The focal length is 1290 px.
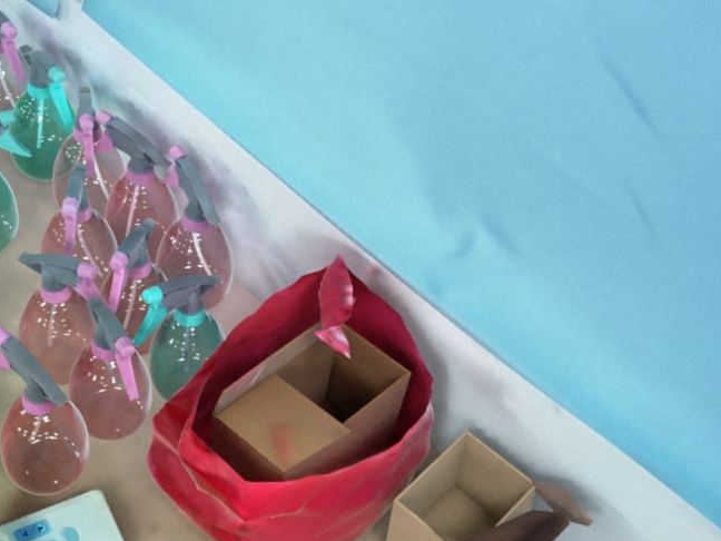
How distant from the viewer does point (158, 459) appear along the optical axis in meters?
1.254

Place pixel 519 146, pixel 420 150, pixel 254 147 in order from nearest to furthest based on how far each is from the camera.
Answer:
pixel 519 146
pixel 420 150
pixel 254 147

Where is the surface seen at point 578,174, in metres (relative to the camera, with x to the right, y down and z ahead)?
(0.182, -0.080, 1.077)

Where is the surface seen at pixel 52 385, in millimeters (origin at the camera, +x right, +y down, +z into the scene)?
(-283, 106, 1185)

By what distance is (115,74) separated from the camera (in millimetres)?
1428

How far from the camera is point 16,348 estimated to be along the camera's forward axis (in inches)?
46.50

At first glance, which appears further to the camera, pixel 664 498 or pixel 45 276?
pixel 45 276

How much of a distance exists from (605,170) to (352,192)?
0.293 metres

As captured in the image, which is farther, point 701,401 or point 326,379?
point 326,379

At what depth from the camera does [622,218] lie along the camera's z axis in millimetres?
1068

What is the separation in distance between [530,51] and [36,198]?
72.5 cm

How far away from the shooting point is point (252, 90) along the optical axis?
4.306 ft

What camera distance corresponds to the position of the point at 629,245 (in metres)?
1.080

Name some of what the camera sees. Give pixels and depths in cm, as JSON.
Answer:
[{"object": "pink bottle", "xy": [60, 432], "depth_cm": 123.3}, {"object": "small open carton", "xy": [472, 493], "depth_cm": 133.8}]

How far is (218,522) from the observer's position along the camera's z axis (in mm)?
1247

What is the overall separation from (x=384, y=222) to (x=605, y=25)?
34.7cm

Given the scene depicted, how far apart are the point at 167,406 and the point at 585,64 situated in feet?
1.605

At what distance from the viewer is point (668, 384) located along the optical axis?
3.702 ft
